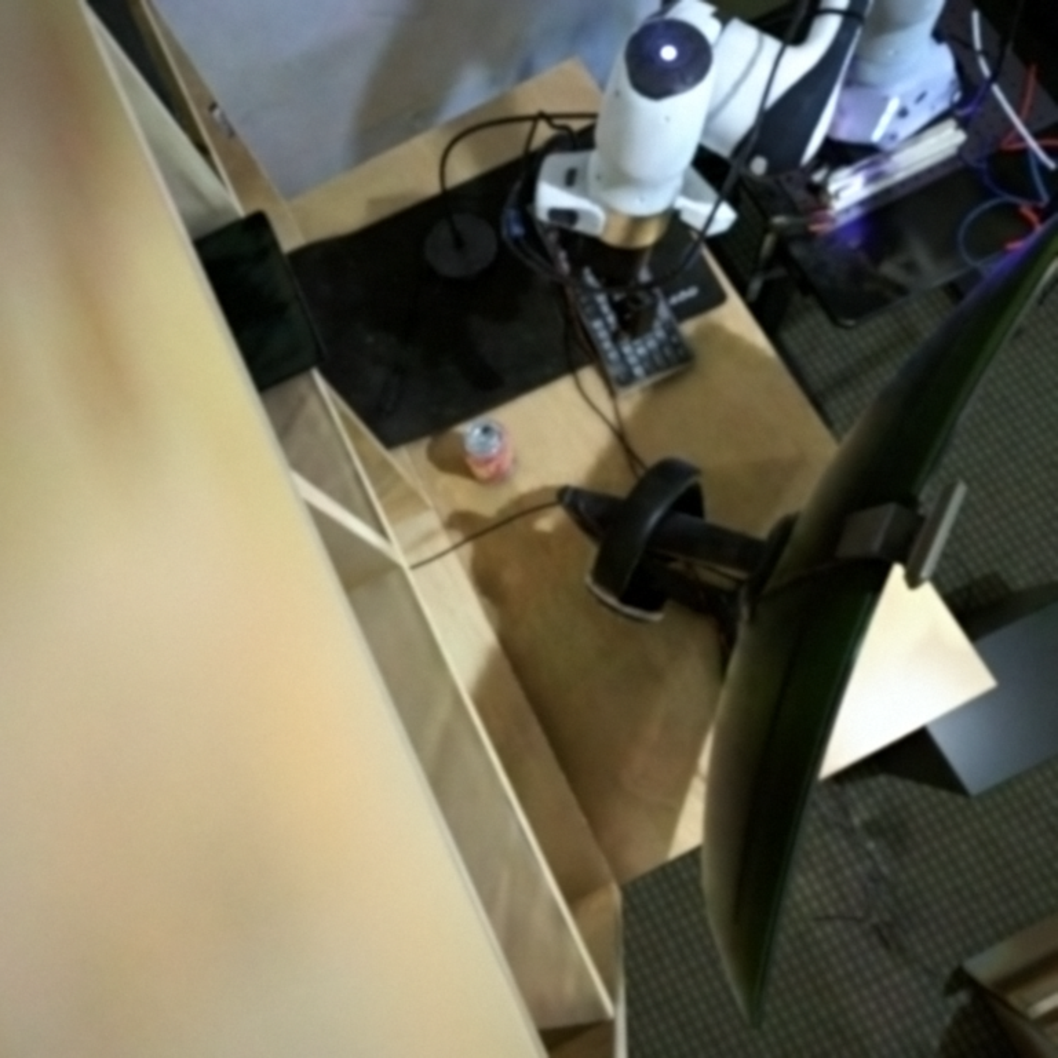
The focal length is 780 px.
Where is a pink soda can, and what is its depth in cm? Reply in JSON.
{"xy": [492, 445], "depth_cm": 108.6}
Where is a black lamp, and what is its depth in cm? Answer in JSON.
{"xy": [466, 243], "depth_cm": 126.9}
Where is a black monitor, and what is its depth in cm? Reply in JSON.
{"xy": [912, 433], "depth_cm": 62.4}
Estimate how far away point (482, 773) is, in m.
0.62
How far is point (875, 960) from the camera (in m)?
1.66
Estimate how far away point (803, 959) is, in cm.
167.7
